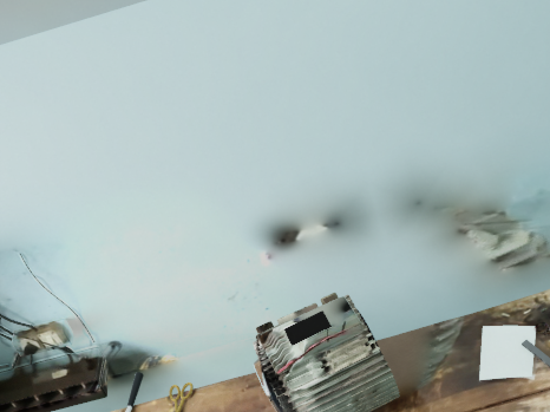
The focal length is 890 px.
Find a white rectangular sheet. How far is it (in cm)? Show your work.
Location: (508, 360)
Edge pixels: (481, 352), (531, 352)
Size in pixels = 531 - 481 = 50 px
True size ≈ 13.7 cm
Depth = focal length * true size / size in pixels = 890 * 13.7 / 50 = 243.9 cm
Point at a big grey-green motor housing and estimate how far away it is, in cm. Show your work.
Location: (320, 351)
Edge pixels: (265, 393), (375, 338)
Size in pixels = sqrt((375 - 265)^2 + (393 - 338)^2) = 123 px
True size ≈ 31.3 cm
Depth = focal length * true size / size in pixels = 890 * 31.3 / 123 = 226.5 cm
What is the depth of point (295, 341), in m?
2.260
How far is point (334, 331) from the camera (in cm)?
225.7
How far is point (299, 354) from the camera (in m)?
2.239
